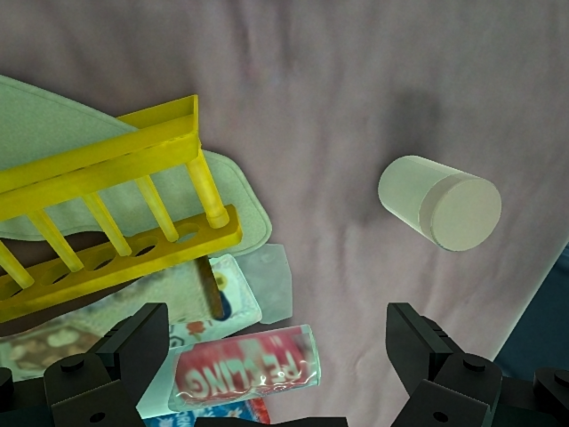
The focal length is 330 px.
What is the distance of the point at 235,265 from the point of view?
0.845 feet

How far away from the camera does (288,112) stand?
235mm

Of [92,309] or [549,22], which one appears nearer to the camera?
[92,309]

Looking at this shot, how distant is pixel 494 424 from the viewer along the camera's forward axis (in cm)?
7.7

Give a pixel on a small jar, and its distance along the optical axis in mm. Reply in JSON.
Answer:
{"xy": [406, 181], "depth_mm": 232}

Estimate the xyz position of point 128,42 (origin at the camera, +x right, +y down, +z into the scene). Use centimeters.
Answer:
(-9.6, -10.6, 20.2)

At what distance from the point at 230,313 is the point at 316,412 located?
17.3 cm

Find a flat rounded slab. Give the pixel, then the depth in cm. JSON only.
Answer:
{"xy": [41, 120], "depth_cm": 20.2}

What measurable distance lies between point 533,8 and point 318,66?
0.17m

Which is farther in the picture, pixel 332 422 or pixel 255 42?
pixel 255 42

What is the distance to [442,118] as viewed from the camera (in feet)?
0.85

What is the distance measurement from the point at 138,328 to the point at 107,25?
7.34 inches

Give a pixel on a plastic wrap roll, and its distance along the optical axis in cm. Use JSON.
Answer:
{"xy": [283, 367], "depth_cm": 23.8}

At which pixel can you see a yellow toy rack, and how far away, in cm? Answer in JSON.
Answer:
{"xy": [60, 179], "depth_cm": 13.7}

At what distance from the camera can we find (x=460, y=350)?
98mm

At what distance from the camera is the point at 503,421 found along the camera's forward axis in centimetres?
7.6

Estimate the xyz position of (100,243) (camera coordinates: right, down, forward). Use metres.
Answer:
(-0.137, 0.022, 0.243)

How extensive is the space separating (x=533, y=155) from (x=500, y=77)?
8.1 cm

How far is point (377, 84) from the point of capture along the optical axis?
0.24 m

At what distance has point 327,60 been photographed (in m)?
0.23

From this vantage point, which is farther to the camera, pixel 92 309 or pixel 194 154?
pixel 92 309
